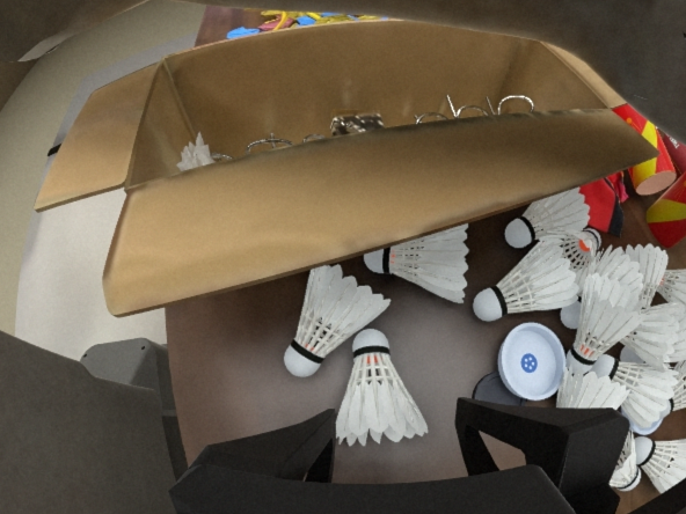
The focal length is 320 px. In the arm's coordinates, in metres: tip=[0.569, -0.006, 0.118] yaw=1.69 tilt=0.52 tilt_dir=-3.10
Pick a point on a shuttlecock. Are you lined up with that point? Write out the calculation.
Shuttlecock: at (612, 301)
Going straight down, the gripper lands at: (387, 414)
Offset right in the image: about 0.180 m
Offset up in the image: about 0.057 m
Image right, in the arm's axes = (cos(yaw), sin(yaw)) = (cos(1.69), sin(1.69)) = (-0.119, 0.993)
Image up, in the arm's axes = (-sin(yaw), cos(yaw)) = (-0.993, -0.119)
Move = offset right * image right + offset up * image up = 0.180 * (-0.119, 0.993) + 0.057 * (-0.993, -0.119) = (-0.078, 0.172) m
New position = tip + move = (0.569, -0.006) + (-0.078, 0.172) = (0.491, 0.166) m
Length of the move = sqrt((-0.078)^2 + 0.172^2) = 0.189 m
Lined up (within 0.02 m)? 0.189 >= 0.02, so no
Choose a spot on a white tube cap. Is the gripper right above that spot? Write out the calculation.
White tube cap: at (530, 347)
Going straight down, the gripper lands at: (387, 414)
Offset right in the image: about 0.115 m
Offset up in the image: about 0.038 m
Image right, in the arm's axes = (cos(yaw), sin(yaw)) = (cos(1.69), sin(1.69)) = (-0.119, 0.993)
Image up, in the arm's axes = (-sin(yaw), cos(yaw)) = (-0.993, -0.119)
Move = offset right * image right + offset up * image up = 0.115 * (-0.119, 0.993) + 0.038 * (-0.993, -0.119) = (-0.051, 0.110) m
New position = tip + move = (0.569, -0.006) + (-0.051, 0.110) = (0.518, 0.104) m
Length of the move = sqrt((-0.051)^2 + 0.110^2) = 0.121 m
Lined up (within 0.02 m)? 0.121 >= 0.02, so no
